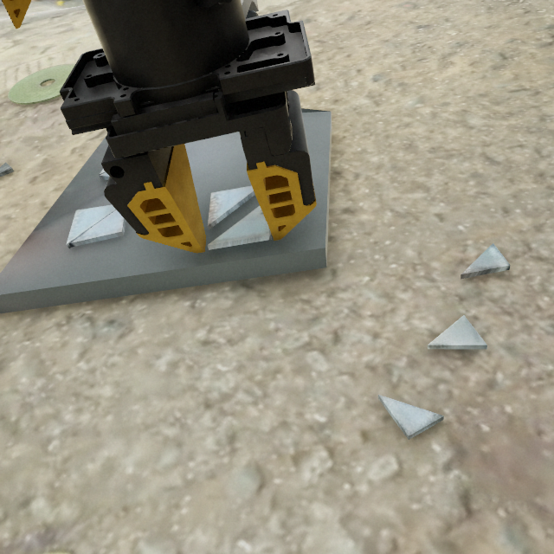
- How do the steel triangle offcut located at (106,231) and the green cutting disc located at (24,96) compare, which is closer to the camera?
- the steel triangle offcut
- How much greater is the camera distance to the spot at (118,242) than to the spot at (240,68)?
- 0.110 m
- Tell me: the spot at (321,162) or the spot at (176,143), which is nearer the camera?
- the spot at (176,143)
